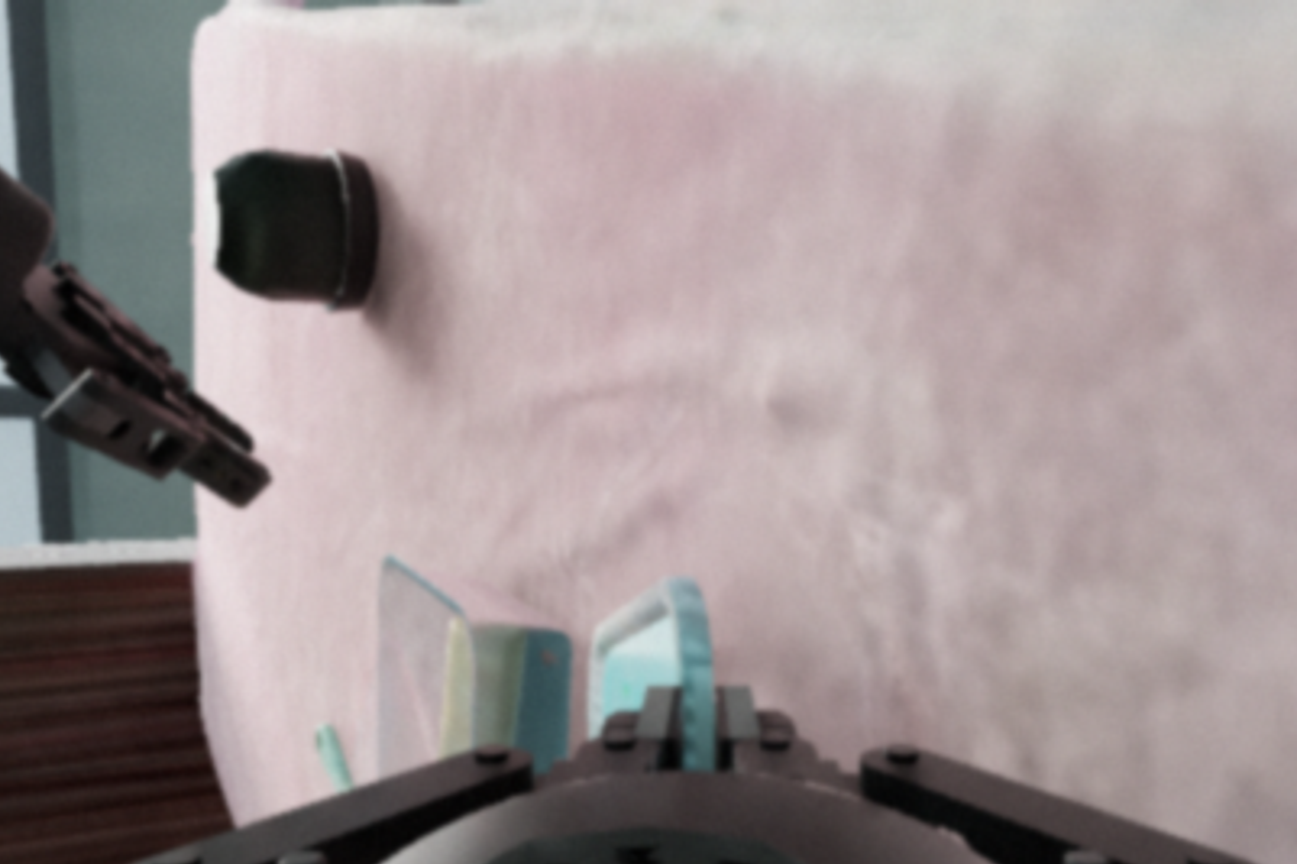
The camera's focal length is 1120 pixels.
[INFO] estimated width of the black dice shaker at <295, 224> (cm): 7.4
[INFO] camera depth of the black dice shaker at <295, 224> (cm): 54.7
